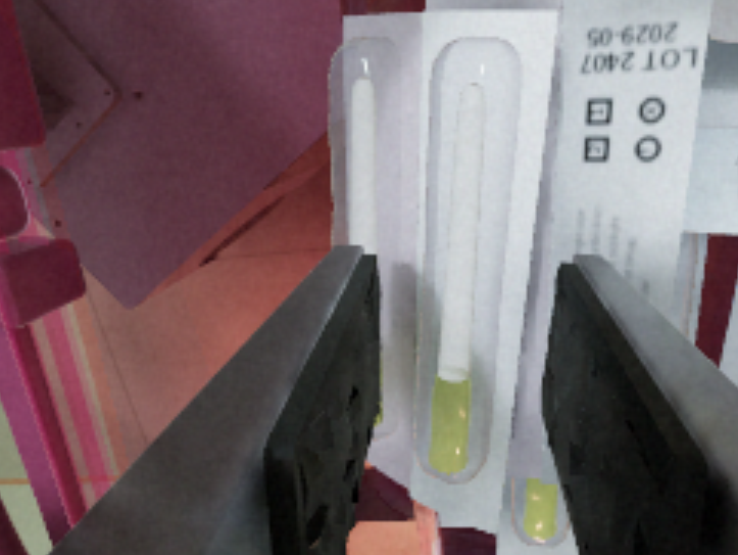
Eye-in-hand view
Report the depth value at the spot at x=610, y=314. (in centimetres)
5.4 centimetres

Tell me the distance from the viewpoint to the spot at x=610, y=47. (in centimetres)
7.3 centimetres

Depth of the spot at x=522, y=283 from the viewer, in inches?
3.1 inches

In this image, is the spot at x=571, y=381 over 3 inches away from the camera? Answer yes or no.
no

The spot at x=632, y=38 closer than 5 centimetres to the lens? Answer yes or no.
no

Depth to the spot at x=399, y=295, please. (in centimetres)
9.2 centimetres

